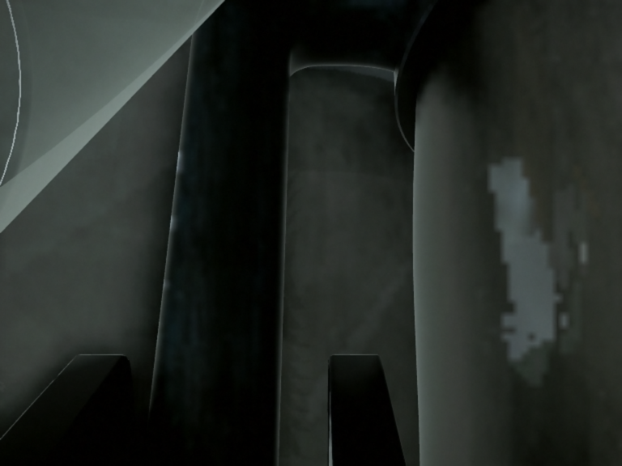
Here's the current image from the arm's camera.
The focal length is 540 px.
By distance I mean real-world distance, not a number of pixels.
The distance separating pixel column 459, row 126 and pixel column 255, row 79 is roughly 3.5 cm.
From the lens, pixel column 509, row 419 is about 6.7 cm away.
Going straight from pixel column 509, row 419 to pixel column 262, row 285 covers 3.7 cm.
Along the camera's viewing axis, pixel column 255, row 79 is 8.9 cm out.
